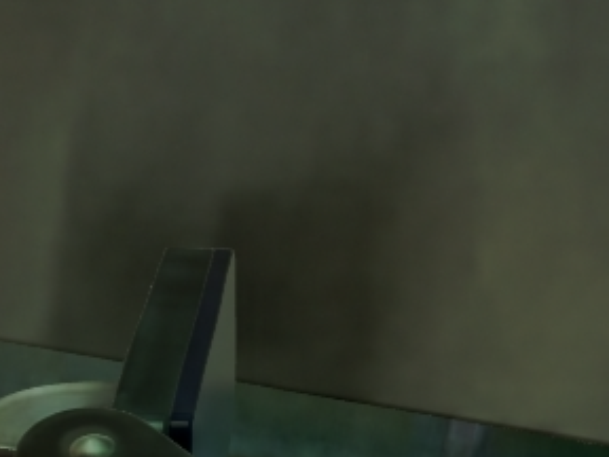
- depth to the surface at (60,295): 0.18 metres
- deeper object, the surface at (13,426) vs the surface at (275,43): The surface at (275,43)
- camera depth of the surface at (373,413): 1.02 metres
- the surface at (174,269) depth (from camera): 0.15 metres
- measured depth of the surface at (383,159): 0.18 metres
- the surface at (62,453) depth: 0.11 metres
